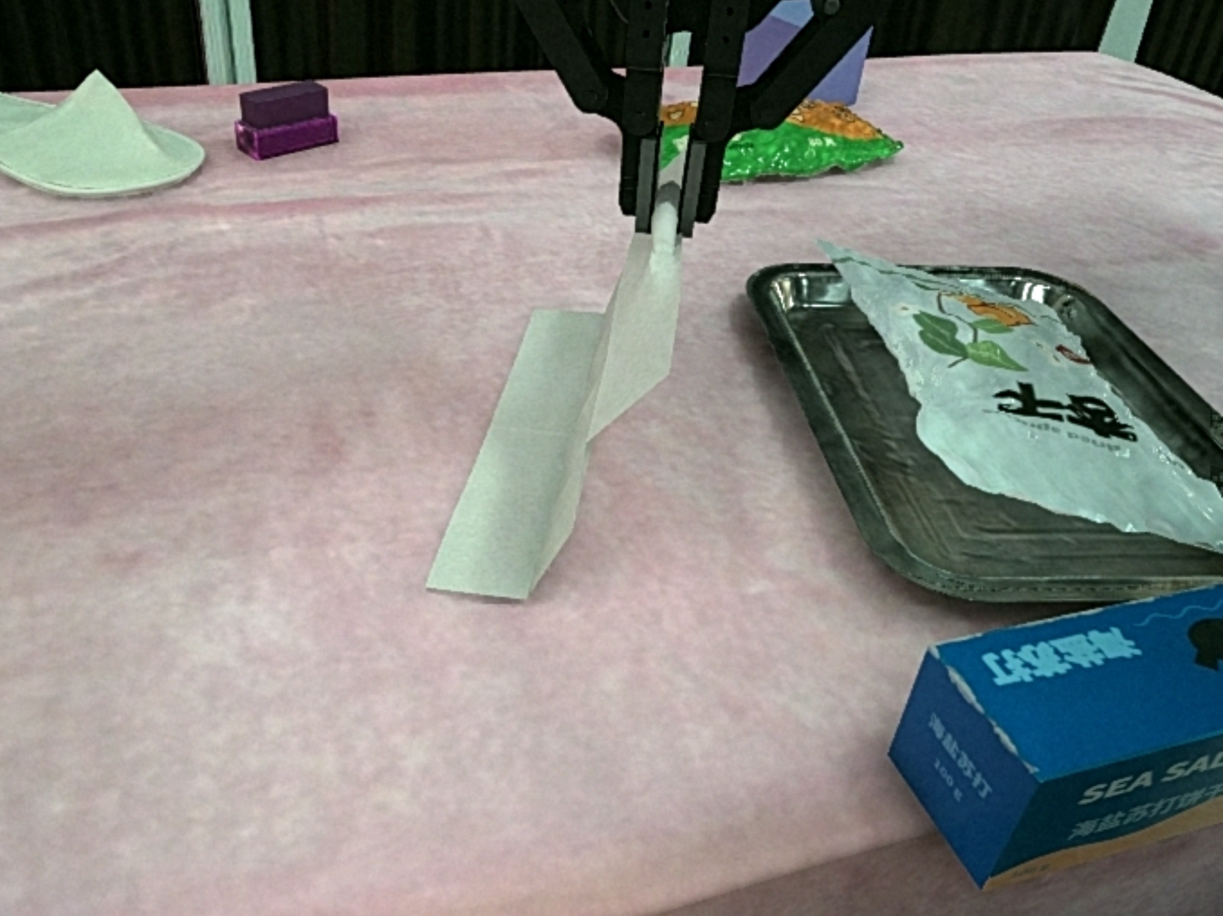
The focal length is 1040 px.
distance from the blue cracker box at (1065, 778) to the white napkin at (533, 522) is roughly 19.9 cm
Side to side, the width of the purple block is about 4.5 cm.
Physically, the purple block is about 6.6 cm in length.
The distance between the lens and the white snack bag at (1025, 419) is 42.2 cm.
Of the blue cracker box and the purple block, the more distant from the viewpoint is the purple block.
